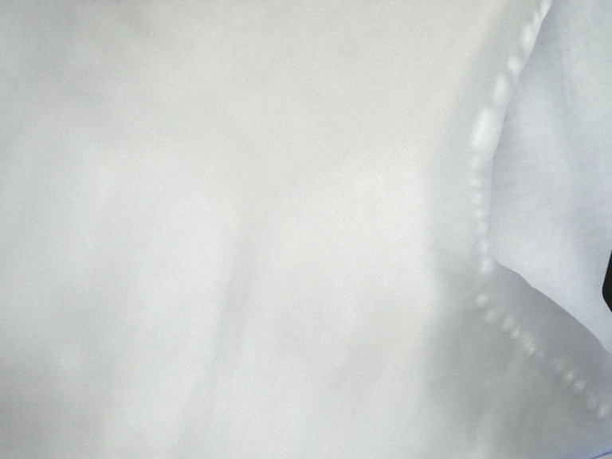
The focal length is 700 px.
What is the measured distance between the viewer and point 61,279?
0.189 ft

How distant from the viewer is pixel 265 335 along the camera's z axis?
0.211 feet

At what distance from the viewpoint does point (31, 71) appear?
65 mm

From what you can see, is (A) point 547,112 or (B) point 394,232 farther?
(A) point 547,112

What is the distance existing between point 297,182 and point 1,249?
0.027m

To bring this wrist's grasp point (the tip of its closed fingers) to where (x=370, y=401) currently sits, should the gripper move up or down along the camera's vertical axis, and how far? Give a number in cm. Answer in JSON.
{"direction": "down", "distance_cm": 1.8}

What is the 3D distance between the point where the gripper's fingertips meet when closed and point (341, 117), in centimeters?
0.8

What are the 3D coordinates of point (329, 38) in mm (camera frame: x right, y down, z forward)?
(2, -18, 67)

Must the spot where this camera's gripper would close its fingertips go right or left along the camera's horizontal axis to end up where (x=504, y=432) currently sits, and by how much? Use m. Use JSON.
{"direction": "right", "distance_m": 0.018}

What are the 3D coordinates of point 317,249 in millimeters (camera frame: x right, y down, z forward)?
(1, 2, 64)

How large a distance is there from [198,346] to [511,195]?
6.0 cm

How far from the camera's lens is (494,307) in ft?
0.213

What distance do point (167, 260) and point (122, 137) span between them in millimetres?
12

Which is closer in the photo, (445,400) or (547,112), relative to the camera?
(445,400)

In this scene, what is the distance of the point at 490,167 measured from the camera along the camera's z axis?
73 millimetres

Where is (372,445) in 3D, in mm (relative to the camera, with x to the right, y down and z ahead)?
(6, 19, 60)

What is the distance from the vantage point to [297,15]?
0.066 meters

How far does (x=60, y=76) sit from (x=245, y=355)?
31 millimetres

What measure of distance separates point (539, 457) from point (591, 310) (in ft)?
0.126

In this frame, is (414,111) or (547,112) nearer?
(414,111)

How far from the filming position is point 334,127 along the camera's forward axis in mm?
67

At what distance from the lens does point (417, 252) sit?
2.41 inches

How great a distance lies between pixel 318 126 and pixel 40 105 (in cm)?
2.6

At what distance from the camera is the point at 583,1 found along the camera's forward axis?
0.335ft

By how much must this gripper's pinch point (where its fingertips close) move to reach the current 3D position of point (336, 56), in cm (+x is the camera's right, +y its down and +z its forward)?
(0.2, -1.3, 0.1)
